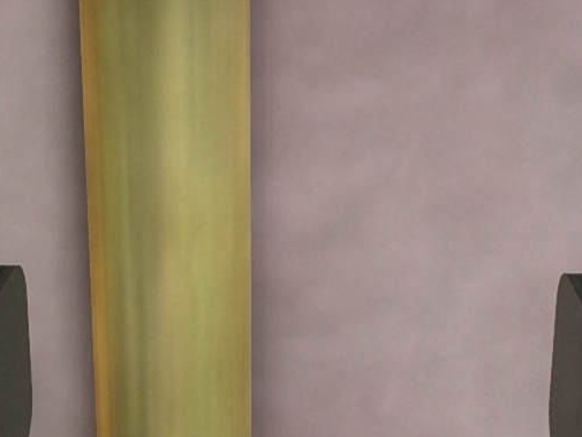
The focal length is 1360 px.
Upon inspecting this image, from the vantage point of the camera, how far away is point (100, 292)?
21.0 centimetres

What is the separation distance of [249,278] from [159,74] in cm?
3.9

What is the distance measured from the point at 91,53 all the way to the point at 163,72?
0.040 feet

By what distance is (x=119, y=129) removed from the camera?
19.9cm

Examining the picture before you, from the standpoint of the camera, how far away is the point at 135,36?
0.634 ft

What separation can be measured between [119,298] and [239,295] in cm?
1.9

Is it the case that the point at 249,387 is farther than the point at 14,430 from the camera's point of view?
Yes

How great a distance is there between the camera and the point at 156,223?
0.201 meters

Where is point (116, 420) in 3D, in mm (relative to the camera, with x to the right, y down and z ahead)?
(-27, 32, 215)

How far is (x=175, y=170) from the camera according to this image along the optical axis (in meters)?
0.199

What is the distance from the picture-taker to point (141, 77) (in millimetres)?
195

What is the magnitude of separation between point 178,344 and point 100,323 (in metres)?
0.014

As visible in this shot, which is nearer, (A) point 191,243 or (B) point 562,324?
(B) point 562,324

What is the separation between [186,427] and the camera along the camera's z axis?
0.212m

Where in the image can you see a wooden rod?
[172, 246]

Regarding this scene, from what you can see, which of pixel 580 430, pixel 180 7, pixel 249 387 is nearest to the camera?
pixel 580 430

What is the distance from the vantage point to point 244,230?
0.691 ft

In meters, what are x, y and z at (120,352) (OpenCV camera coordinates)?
(-0.026, 0.021, 0.210)
